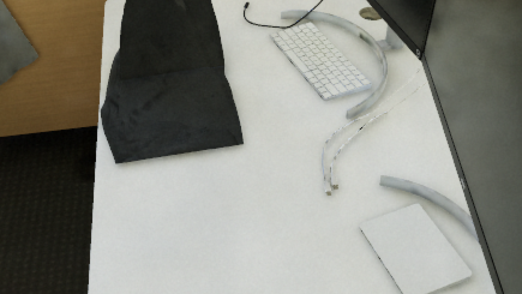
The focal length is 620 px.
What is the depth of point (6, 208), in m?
2.101
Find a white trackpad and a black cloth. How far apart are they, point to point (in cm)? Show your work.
White trackpad: at (407, 255), depth ≈ 98.5 cm
Black cloth: at (185, 77), depth ≈ 133.6 cm
Offset in the image plane ≈ 50.8 cm
Depth offset = 133.6 - 98.5 = 35.1 cm
Distance = √(offset in the image plane² + depth offset²) = √(50.8² + 35.1²) = 61.7 cm
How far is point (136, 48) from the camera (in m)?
1.352
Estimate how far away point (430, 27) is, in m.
1.019
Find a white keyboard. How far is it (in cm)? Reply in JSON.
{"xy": [331, 84], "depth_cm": 131.7}
